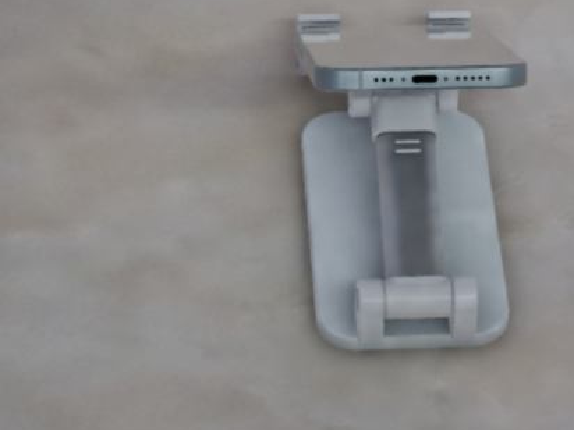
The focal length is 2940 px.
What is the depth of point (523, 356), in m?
1.023
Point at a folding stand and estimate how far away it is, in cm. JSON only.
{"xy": [435, 201], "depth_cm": 102.4}
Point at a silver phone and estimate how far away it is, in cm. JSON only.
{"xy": [403, 66], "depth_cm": 97.2}
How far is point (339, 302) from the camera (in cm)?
102.4
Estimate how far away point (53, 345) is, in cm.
100.9
